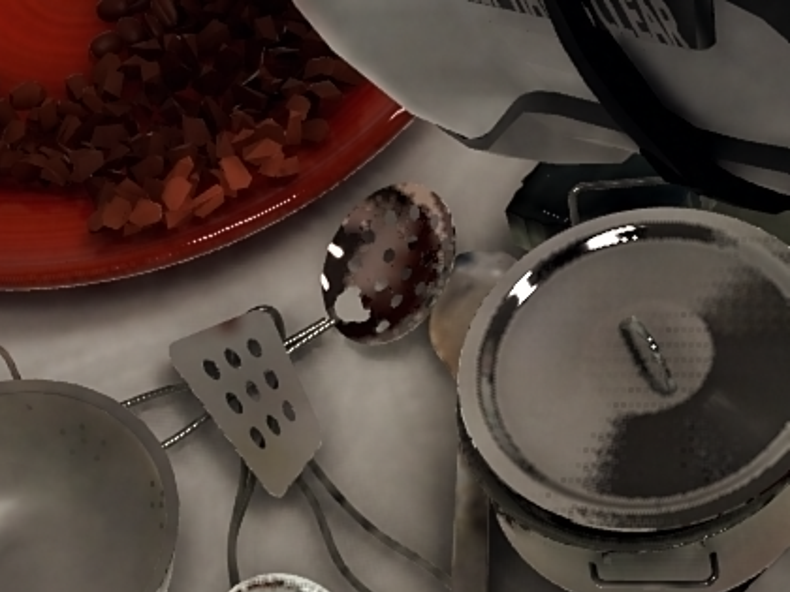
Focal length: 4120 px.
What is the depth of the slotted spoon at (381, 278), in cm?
112.1
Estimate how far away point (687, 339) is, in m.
1.04
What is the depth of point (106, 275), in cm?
112.4
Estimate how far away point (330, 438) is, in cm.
110.8
